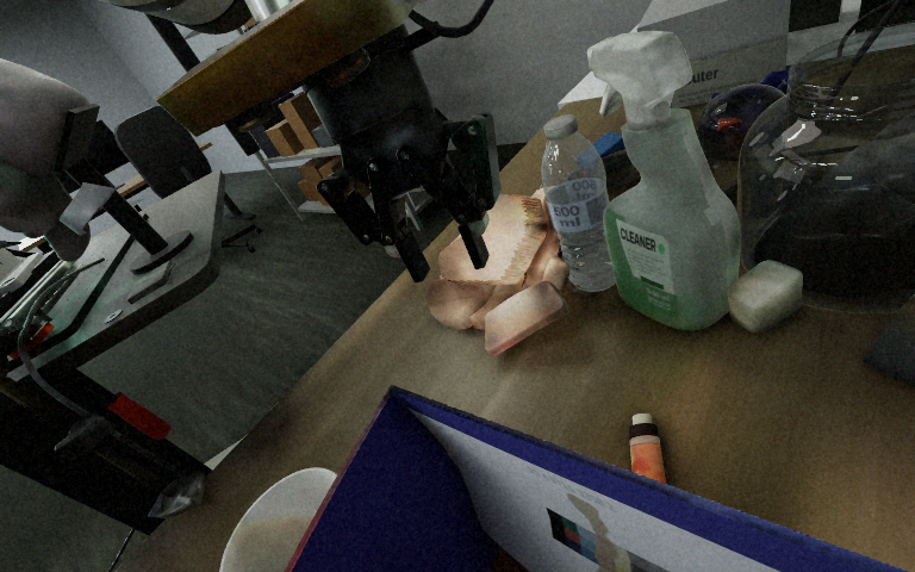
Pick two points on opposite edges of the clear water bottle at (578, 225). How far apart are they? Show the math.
Real span: about 19.8 cm
Edge pixels: (562, 115), (588, 291)
Span in pixels = sqrt((588 - 562)^2 + (291 - 115)^2) = 178 px
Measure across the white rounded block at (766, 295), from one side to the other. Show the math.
Real span: about 5.1 cm
Edge pixels: (749, 271), (783, 319)
Span in pixels = sqrt((783 - 749)^2 + (319 - 271)^2) = 59 px
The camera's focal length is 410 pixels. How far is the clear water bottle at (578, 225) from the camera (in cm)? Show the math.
Depth = focal length * real span / span in pixels = 410 * 19.8 / 178 = 45.6 cm
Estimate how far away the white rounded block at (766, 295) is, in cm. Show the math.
Depth = focal length * real span / span in pixels = 410 * 5.1 / 59 = 35.4 cm
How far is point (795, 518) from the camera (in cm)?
26.4
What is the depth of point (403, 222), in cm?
33.1
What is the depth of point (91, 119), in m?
0.47
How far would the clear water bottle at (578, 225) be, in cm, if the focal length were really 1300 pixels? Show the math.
Depth = focal length * real span / span in pixels = 1300 * 19.8 / 178 = 144.6 cm
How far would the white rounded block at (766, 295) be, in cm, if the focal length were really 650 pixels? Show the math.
Depth = focal length * real span / span in pixels = 650 * 5.1 / 59 = 56.2 cm
